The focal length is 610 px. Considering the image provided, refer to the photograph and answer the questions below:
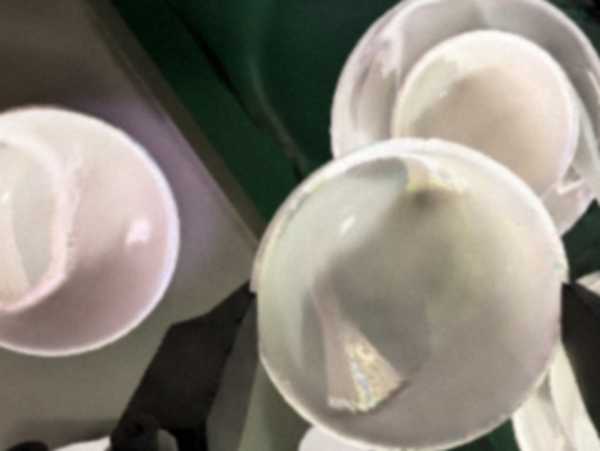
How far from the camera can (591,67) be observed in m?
0.227

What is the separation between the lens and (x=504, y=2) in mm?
228

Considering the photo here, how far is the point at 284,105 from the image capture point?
0.925ft

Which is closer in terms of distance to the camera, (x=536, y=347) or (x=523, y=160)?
(x=536, y=347)

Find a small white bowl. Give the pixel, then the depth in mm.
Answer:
[29, 239], 250 mm

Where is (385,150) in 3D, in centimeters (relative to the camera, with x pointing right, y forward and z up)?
(1.8, 12.6, 1.6)

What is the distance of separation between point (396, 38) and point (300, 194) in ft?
0.471

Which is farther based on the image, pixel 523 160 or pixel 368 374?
pixel 523 160

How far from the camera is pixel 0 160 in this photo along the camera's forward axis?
23.6 cm

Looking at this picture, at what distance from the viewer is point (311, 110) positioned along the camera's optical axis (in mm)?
282

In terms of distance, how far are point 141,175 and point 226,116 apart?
2.44 inches

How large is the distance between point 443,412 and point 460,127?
0.156 metres

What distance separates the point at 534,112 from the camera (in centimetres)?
24.3

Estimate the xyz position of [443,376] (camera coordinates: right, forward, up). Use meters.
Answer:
(0.038, 0.159, -0.039)

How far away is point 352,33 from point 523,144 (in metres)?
0.093

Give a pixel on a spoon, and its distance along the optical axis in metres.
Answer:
(587,158), 0.233 metres

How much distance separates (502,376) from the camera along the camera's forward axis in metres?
0.144

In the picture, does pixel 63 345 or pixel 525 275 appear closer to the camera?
pixel 525 275

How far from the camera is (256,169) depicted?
0.946ft
